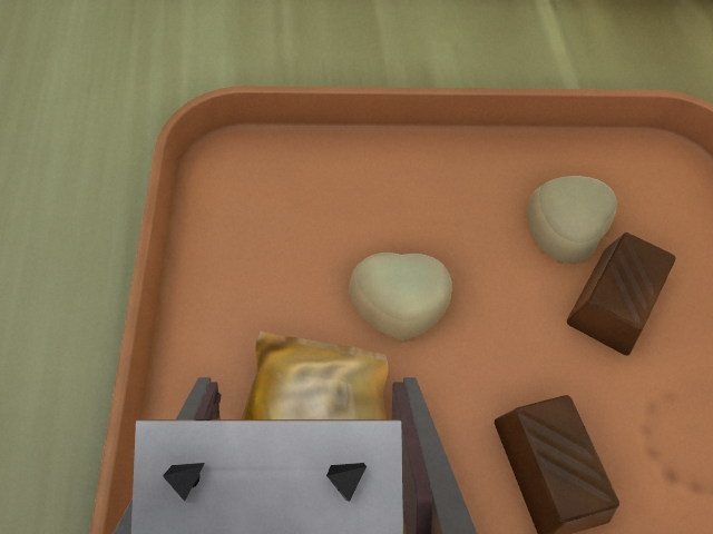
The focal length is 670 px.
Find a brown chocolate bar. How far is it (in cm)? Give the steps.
Position in the image: (547, 444)
Edge pixels: (533, 403), (583, 530)
Size in pixels = sqrt((583 - 533)**2 + (530 - 403)**2) = 136 px
Real size ~ 3.7 cm
Distance = focal length * real size / size in pixels = 670 * 3.7 / 136 = 18.2 cm
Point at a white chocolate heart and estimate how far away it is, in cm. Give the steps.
Position in the image: (567, 216)
Edge pixels: (544, 251), (593, 178)
Size in pixels = sqrt((593 - 544)**2 + (251 - 178)**2) = 88 px
Real size ~ 3.2 cm
Distance = focal length * real size / size in pixels = 670 * 3.2 / 88 = 24.4 cm
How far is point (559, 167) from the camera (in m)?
0.260
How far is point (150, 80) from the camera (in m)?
0.286
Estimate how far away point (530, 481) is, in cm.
19.1
